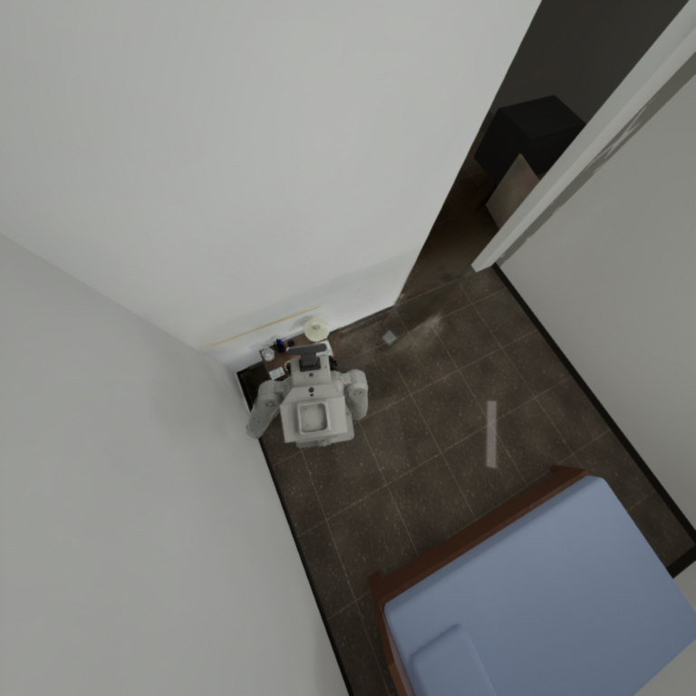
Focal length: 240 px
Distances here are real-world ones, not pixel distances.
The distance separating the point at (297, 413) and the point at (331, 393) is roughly 16.3 cm.
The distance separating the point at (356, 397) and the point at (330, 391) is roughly 26.4 cm.
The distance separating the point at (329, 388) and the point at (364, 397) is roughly 30.5 cm.
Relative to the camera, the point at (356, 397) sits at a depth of 126.8 cm.
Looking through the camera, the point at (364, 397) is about 128.9 cm away.
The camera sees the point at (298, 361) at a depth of 116.0 cm.
